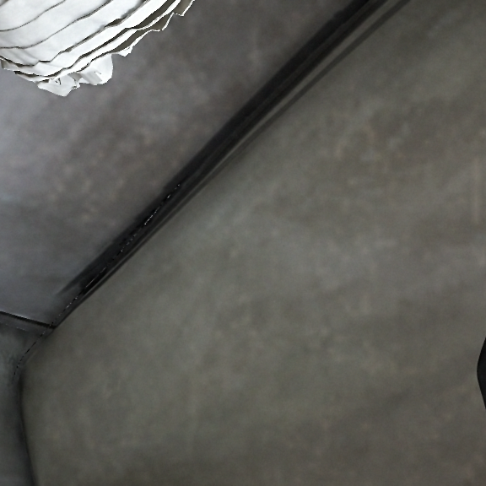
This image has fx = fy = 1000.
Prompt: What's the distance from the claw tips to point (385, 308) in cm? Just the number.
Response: 31.7

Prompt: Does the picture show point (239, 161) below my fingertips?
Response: no

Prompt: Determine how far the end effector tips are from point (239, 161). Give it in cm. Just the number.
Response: 40.7

